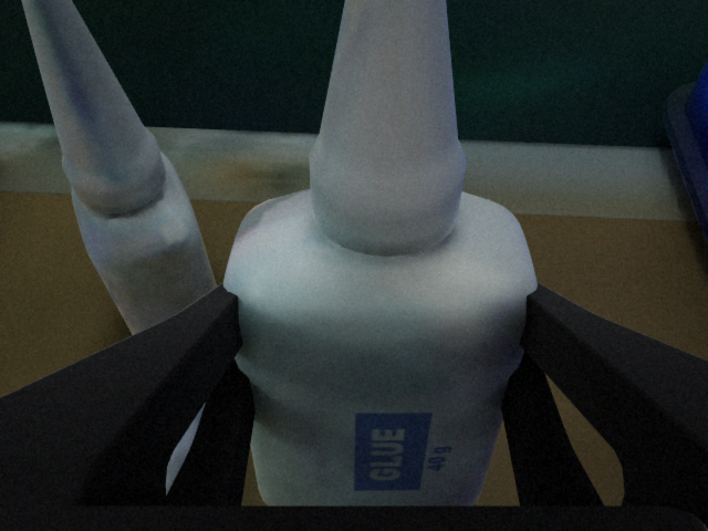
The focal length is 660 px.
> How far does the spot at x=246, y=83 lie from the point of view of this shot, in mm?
333 mm
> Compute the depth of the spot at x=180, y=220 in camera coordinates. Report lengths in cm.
18.6 cm
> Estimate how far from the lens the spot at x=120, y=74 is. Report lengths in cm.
33.7 cm
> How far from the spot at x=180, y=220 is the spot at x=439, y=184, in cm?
10.9 cm
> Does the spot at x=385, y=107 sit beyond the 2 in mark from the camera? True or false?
True
